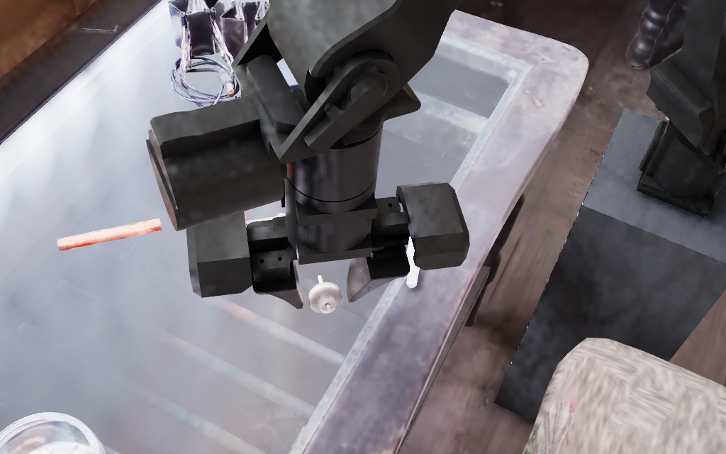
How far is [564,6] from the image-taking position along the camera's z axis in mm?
1536

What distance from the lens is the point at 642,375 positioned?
689 millimetres

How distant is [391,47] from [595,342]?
43.2cm

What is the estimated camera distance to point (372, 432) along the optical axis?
55.3 cm

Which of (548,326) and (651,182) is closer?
(651,182)

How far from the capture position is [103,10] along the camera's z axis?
2.659 ft

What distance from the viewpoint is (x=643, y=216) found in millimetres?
689

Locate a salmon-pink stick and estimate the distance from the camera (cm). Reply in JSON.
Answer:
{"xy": [154, 228], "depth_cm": 64.1}

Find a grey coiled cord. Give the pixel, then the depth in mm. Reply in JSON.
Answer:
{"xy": [225, 75], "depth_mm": 732}

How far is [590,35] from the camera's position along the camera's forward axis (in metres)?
1.49

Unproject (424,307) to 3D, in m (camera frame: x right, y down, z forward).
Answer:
(0.048, 0.063, 0.617)

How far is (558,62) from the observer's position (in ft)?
2.63

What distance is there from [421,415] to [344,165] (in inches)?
25.06

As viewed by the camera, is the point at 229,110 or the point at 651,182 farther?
the point at 651,182

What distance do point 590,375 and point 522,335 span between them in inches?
15.73

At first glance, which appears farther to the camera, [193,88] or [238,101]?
[193,88]

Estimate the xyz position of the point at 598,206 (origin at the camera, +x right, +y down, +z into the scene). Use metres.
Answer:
(0.207, -0.018, 0.693)

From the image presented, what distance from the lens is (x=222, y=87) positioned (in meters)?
0.73

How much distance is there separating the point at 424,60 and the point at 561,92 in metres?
0.42

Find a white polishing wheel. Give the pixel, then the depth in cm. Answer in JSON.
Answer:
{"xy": [320, 294], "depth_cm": 59.5}
